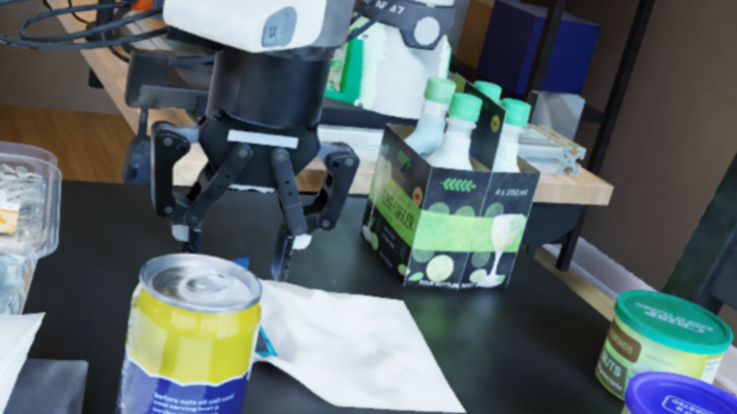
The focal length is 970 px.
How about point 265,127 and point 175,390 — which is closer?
point 175,390

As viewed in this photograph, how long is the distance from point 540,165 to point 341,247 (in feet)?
1.625

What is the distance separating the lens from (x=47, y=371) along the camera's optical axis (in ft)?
1.723

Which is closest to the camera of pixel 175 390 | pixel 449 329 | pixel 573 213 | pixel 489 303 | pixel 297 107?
pixel 175 390

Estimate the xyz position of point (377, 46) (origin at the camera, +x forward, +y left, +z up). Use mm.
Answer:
(1179, -11, 196)

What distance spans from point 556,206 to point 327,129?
0.364m

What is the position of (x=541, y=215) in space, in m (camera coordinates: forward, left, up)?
(1.315, -0.234, -0.012)

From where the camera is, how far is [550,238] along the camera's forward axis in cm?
133.9

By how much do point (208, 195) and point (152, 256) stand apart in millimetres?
161

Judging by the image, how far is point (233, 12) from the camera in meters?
0.541

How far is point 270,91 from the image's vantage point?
1.982ft

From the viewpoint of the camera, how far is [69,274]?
0.719 m

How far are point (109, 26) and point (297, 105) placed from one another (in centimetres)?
12.3

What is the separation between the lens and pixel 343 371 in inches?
26.39

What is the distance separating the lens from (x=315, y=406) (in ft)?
2.047

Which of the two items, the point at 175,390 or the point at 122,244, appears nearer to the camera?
the point at 175,390

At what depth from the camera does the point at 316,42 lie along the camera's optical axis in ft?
1.950
